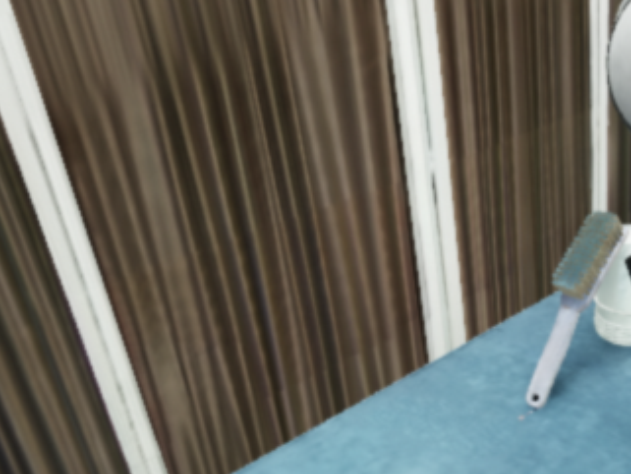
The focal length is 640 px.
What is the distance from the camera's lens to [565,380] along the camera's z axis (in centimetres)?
62.3

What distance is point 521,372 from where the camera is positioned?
0.649m

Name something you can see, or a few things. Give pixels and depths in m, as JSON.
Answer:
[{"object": "grey brush", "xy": [610, 238], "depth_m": 0.603}]

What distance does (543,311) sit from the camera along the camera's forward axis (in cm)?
74.1

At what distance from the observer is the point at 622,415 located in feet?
1.848

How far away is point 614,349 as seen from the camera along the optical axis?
651 mm

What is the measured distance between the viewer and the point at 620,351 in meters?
0.646
